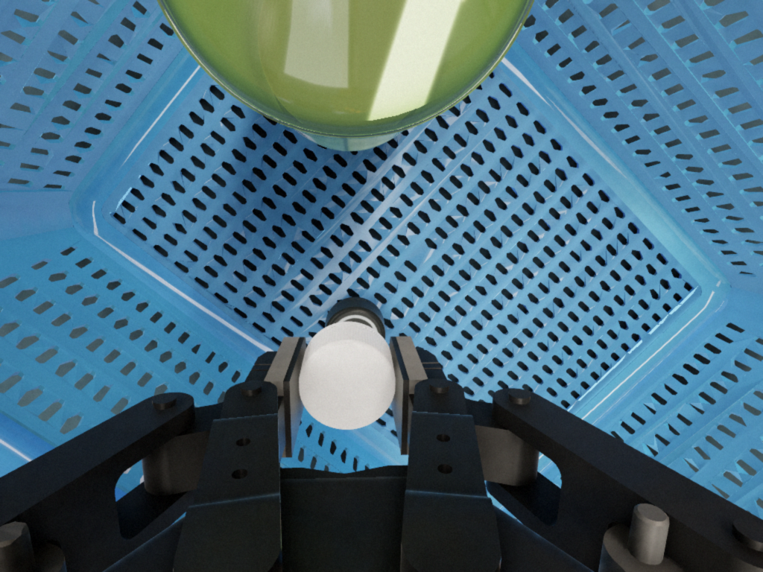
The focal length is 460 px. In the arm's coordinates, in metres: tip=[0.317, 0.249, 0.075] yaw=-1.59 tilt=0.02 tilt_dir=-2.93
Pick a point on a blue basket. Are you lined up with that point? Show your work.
Blue basket: pixel (627, 379)
Spot straight below the gripper: (348, 307)
Error right in the image ≈ 0.155 m
Error up in the image ≈ -0.046 m
Image right, in the arm's axes = (cos(yaw), sin(yaw)) = (cos(-1.59), sin(-1.59)) = (-0.019, -1.000)
Image up, in the arm's axes = (-sin(yaw), cos(yaw)) = (1.000, -0.019)
Move = error right · image right + error up · image up = 0.155 · (-0.019, -1.000) + (-0.046) · (1.000, -0.019) = (-0.049, -0.154) m
New position = tip + move = (0.317, 0.249) + (-0.049, -0.154) = (0.268, 0.095) m
Distance to move = √((-0.049)² + (-0.154)²) = 0.162 m
Lined up (within 0.02 m)? 0.162 ≥ 0.02, so no
